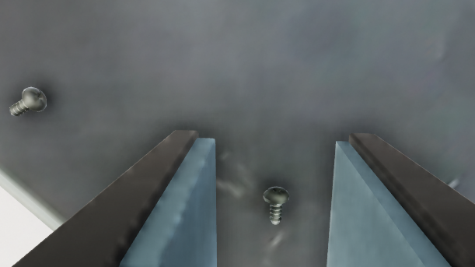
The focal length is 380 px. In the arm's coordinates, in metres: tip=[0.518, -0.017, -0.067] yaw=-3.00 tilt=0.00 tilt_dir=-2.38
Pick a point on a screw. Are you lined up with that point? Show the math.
Screw: pixel (29, 95)
Spot straight below the gripper: (269, 181)
Error right in the image ≈ -0.048 m
Error up in the image ≈ 0.019 m
Image right, in the arm's axes = (cos(yaw), sin(yaw)) = (cos(-3.00), sin(-3.00)) = (-0.990, -0.141)
Image up, in the arm's axes = (-sin(yaw), cos(yaw)) = (0.141, -0.990)
Move = error right * image right + error up * image up = -0.048 * (-0.990, -0.141) + 0.019 * (0.141, -0.990) = (0.050, -0.012) m
Goal = tip + move = (0.518, -0.017) + (0.050, -0.012) = (0.568, -0.029) m
Length of the move = sqrt(0.050^2 + (-0.012)^2) = 0.051 m
Lined up (within 0.02 m)? 0.051 >= 0.02, so no
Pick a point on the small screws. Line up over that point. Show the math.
Small screws: pixel (281, 194)
Spot straight below the gripper: (269, 181)
Error right in the image ≈ 0.003 m
Error up in the image ≈ -0.001 m
Image right, in the arm's axes = (cos(yaw), sin(yaw)) = (cos(-3.00), sin(-3.00)) = (-0.990, -0.141)
Image up, in the arm's axes = (-sin(yaw), cos(yaw)) = (0.141, -0.990)
Move = error right * image right + error up * image up = 0.003 * (-0.990, -0.141) + (-0.001) * (0.141, -0.990) = (-0.003, 0.001) m
Goal = tip + move = (0.518, -0.017) + (-0.003, 0.001) = (0.515, -0.016) m
Length of the move = sqrt((-0.003)^2 + 0.001^2) = 0.003 m
Lined up already (within 0.02 m)? 0.003 < 0.02, so yes
